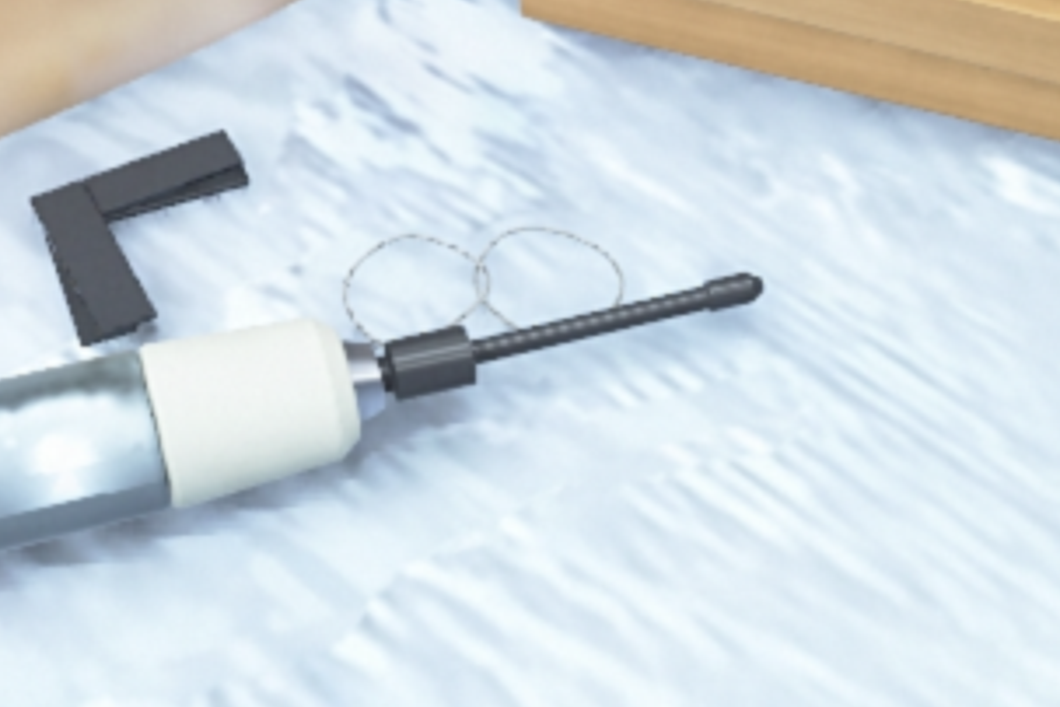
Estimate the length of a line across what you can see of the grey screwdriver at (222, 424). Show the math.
Real span ≈ 4.1 cm
Opposite edges: (205, 336), (235, 492)
Span in pixels = sqrt((235 - 205)^2 + (492 - 336)^2) = 159 px
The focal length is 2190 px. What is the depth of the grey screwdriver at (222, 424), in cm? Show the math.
Depth = focal length * real span / span in pixels = 2190 * 4.1 / 159 = 56.5 cm
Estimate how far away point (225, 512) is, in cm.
57.6
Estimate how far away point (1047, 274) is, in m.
0.65
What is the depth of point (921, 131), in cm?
69.3
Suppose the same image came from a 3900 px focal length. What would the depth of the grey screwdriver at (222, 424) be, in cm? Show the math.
Depth = focal length * real span / span in pixels = 3900 * 4.1 / 159 = 100.6 cm
